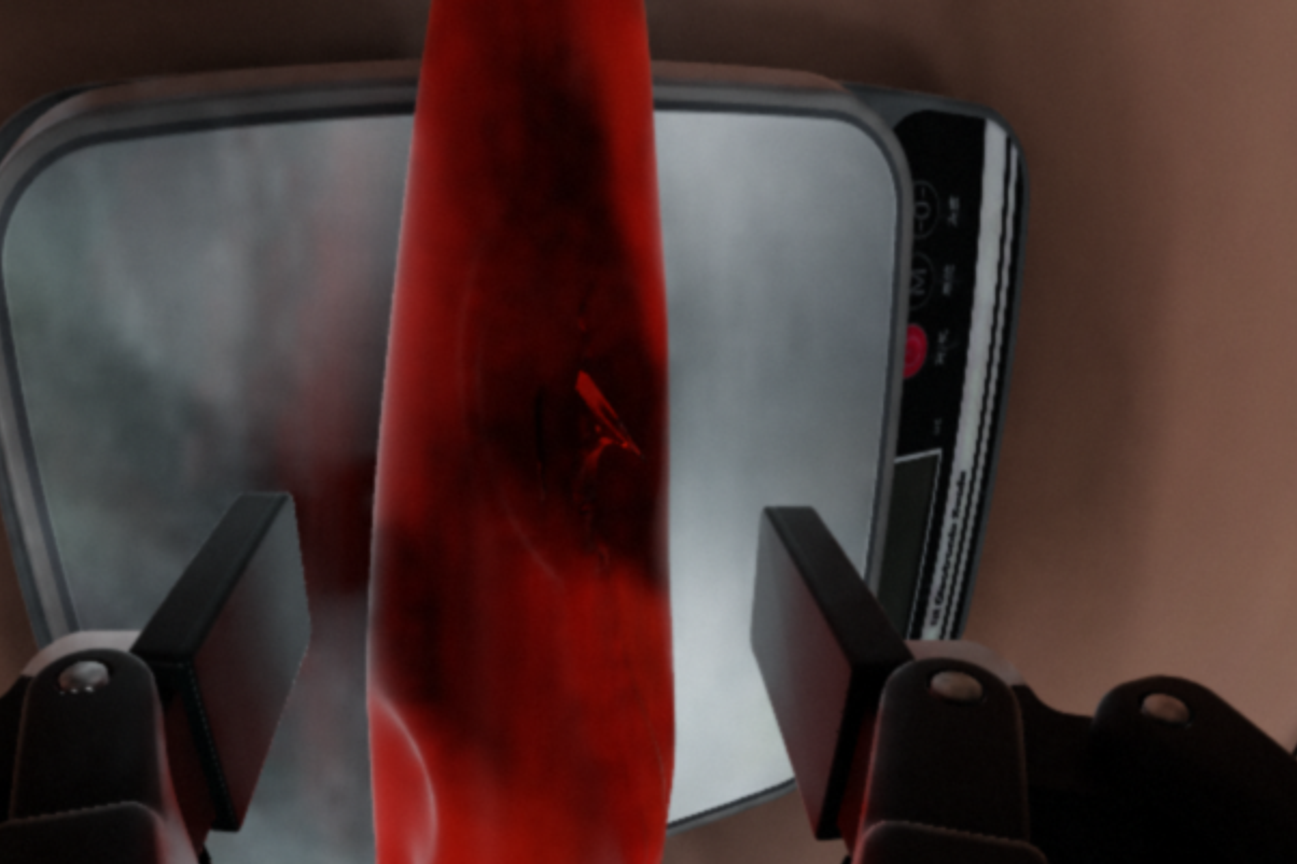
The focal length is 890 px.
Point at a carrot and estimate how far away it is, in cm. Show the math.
Position in the image: (485, 791)
Edges: (379, 428), (669, 422)
Span in the image = sqrt((669 - 379)^2 + (428 - 422)^2) = 290 px
True span: about 3.3 cm
Depth = focal length * true span / span in the image = 890 * 3.3 / 290 = 10.1 cm
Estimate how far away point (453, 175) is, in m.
0.088
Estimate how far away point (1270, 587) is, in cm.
33.9
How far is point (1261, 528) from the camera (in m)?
0.313
